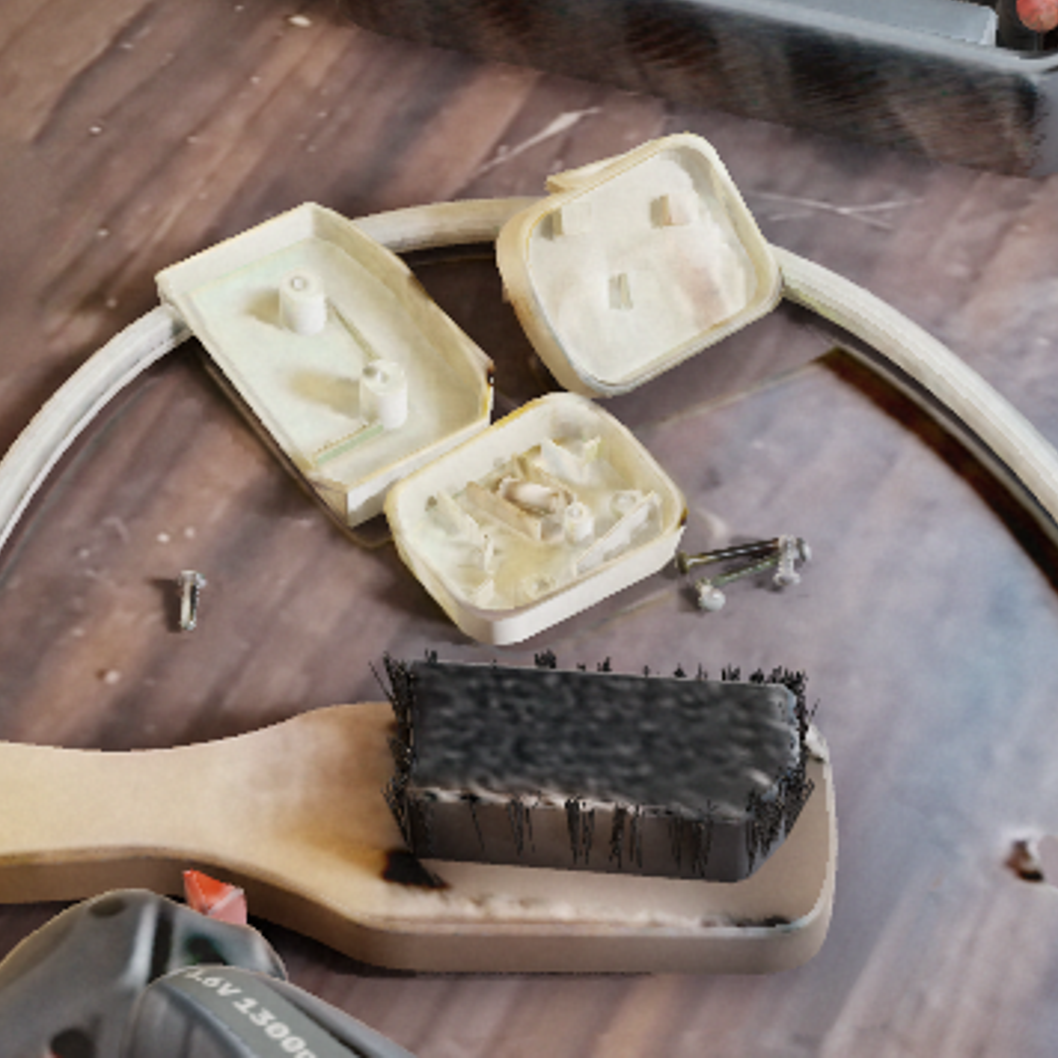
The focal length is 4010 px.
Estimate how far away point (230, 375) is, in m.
0.761
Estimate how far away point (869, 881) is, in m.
0.679
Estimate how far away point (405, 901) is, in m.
0.661
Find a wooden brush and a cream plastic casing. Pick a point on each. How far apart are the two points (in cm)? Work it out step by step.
Wooden brush: pixel (586, 872), depth ≈ 66.6 cm
Cream plastic casing: pixel (575, 512), depth ≈ 73.2 cm
Gap in the image plane ≈ 5.5 cm
Depth gap = 73.2 - 66.6 = 6.6 cm
Total distance = √(gap in the image plane² + depth gap²) = √(5.5² + 6.6²) = 8.6 cm
